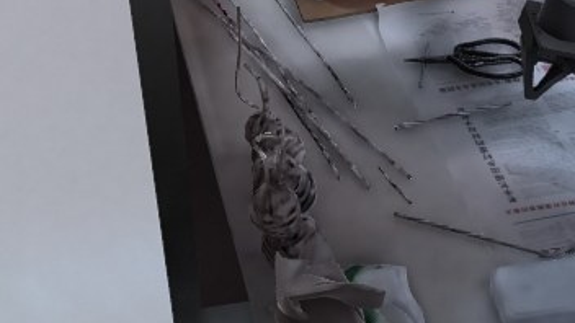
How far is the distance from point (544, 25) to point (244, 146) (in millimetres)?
382

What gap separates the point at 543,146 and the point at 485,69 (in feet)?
0.548

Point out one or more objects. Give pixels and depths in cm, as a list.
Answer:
- woven gourd (280, 225): 132.5 cm

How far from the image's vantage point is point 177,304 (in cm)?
240.6

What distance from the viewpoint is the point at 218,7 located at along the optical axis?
180.3 cm

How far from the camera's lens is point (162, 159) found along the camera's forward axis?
8.951ft

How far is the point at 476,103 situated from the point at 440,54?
0.369 feet

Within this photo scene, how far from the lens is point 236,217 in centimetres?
146.9

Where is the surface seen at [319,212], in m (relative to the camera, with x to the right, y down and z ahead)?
(0.036, 0.057, 1.470)

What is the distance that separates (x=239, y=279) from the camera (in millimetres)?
2366

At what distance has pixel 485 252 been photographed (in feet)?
4.630

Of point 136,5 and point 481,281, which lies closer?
point 481,281

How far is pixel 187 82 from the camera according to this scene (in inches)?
81.86

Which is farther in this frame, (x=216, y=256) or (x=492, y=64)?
(x=216, y=256)

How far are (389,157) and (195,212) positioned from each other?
0.774m

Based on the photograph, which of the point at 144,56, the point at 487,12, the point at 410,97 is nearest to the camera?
the point at 410,97

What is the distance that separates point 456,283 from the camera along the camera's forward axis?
4.517ft

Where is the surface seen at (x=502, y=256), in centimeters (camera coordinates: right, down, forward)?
(23.0, 10.3, 140.0)
